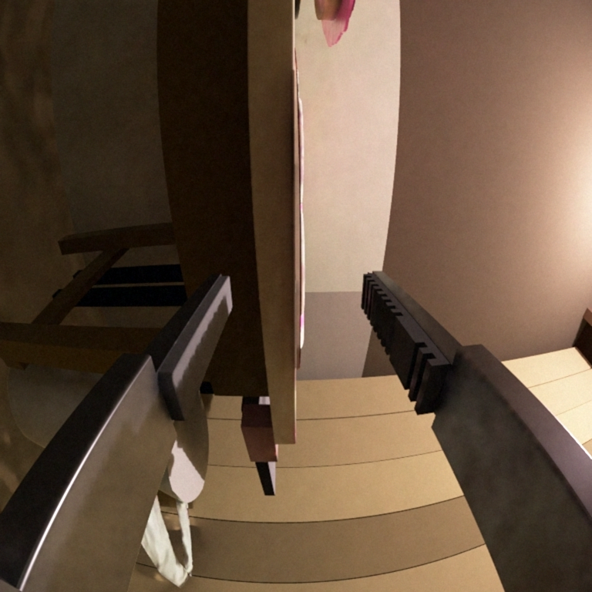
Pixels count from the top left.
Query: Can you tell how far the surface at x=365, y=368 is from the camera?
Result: ~130.0 centimetres
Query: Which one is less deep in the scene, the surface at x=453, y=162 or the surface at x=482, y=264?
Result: the surface at x=453, y=162
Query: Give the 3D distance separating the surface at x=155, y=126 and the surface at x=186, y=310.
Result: ~93.0 centimetres
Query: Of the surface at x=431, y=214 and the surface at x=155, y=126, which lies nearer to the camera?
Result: the surface at x=155, y=126
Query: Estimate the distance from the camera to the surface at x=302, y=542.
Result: ~69.3 centimetres
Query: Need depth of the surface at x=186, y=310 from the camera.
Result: ~6.8 centimetres
